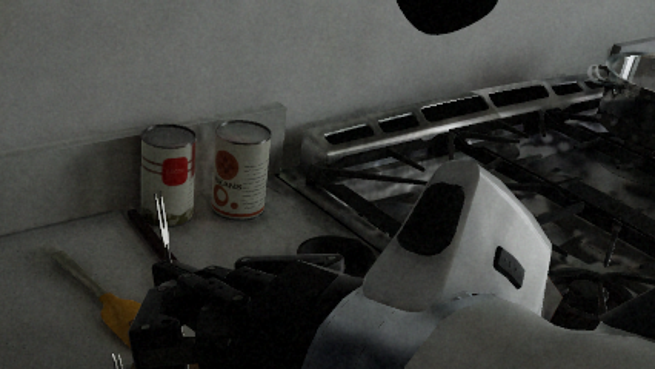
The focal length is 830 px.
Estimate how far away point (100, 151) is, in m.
1.043
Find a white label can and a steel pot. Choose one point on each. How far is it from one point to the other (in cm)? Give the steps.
White label can: pixel (245, 183), depth ≈ 106.9 cm
Steel pot: pixel (645, 97), depth ≈ 124.4 cm
Difference across the image ≈ 61.9 cm
Depth difference = 124.4 − 106.9 = 17.5 cm
Distance = √(difference across the image² + depth difference²) = √(61.9² + 17.5²) = 64.3 cm
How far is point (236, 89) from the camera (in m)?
1.137
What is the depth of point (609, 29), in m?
1.522
